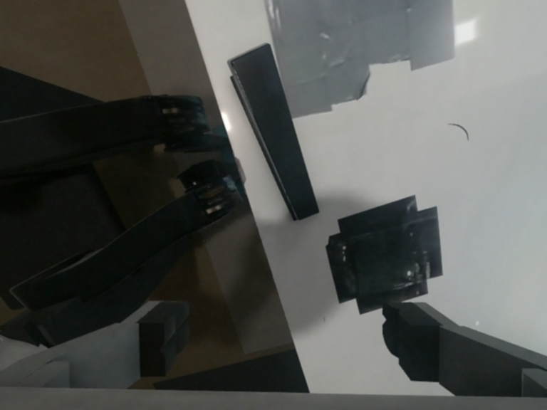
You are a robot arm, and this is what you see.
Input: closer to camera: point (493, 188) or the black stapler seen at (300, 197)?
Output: the black stapler seen at (300, 197)
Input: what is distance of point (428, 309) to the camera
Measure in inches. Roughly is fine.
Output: ~3 inches
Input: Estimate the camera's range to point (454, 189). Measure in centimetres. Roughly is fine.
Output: ~25 centimetres
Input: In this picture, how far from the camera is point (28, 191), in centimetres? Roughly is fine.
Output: ~50 centimetres
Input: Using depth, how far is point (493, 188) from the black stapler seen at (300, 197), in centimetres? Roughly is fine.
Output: ~26 centimetres
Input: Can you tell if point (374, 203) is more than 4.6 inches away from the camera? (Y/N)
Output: Y
